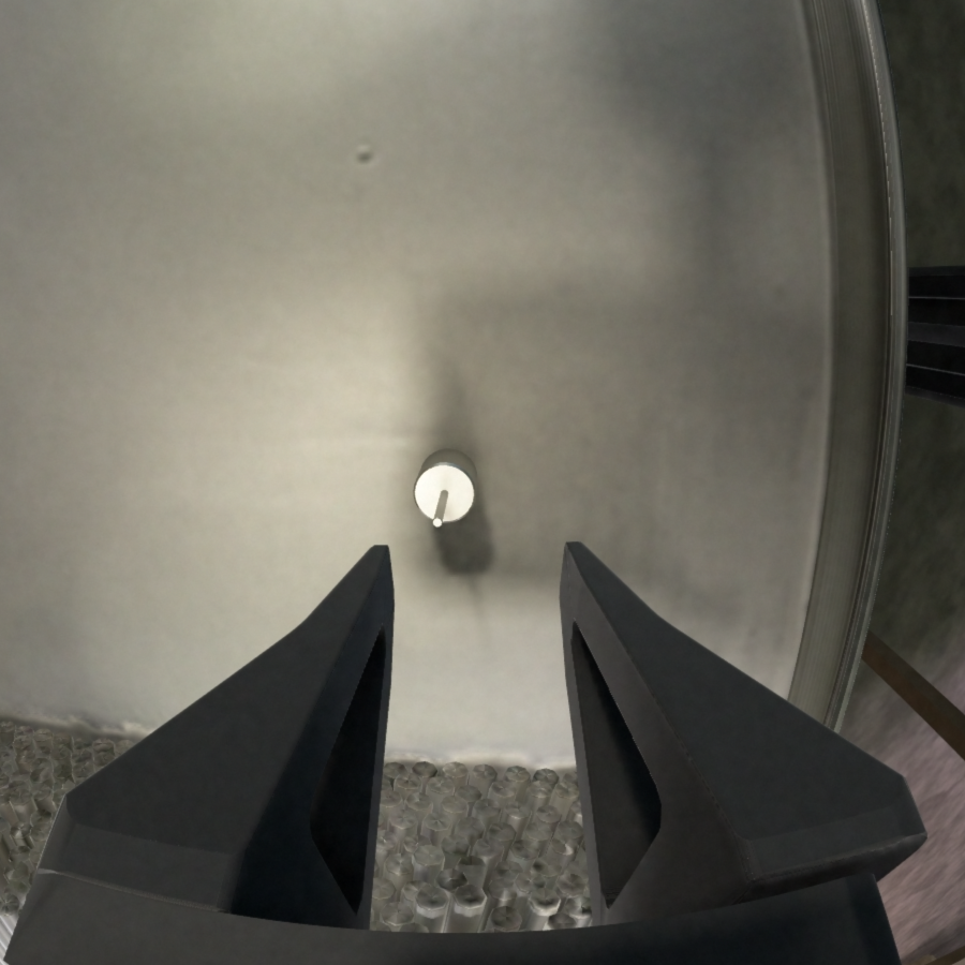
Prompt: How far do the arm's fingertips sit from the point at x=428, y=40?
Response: roughly 15.0 cm

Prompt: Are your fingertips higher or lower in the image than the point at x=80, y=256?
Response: lower

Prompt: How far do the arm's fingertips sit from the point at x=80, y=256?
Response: roughly 16.5 cm

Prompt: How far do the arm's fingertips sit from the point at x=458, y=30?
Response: roughly 15.2 cm

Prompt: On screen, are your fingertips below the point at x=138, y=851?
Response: no

